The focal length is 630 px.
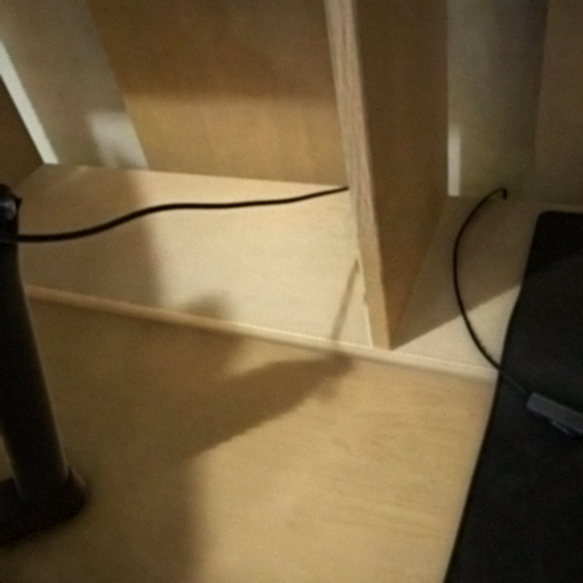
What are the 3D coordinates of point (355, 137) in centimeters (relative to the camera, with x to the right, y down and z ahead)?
(4.3, -10.3, 42.2)

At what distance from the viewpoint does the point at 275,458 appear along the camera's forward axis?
524mm

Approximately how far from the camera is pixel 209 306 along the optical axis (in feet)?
2.121

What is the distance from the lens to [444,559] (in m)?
0.441

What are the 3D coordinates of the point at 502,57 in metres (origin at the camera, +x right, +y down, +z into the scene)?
(0.208, -0.231, 0.625)

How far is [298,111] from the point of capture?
0.715 metres

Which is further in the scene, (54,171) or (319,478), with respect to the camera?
(54,171)

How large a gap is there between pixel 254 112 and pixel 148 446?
1.311ft

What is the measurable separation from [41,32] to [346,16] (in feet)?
1.985

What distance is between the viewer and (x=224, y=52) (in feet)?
2.293

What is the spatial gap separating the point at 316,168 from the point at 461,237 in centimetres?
20.1

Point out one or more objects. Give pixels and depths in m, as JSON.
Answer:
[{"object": "lamp cord switch", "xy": [547, 408], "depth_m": 0.482}]

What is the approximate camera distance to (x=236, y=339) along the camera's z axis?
633mm

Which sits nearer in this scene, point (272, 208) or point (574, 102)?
point (574, 102)

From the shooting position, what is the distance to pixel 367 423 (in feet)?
1.753

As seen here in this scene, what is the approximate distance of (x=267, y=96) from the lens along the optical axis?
2.351 ft

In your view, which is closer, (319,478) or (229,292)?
(319,478)

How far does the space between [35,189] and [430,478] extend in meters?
0.681
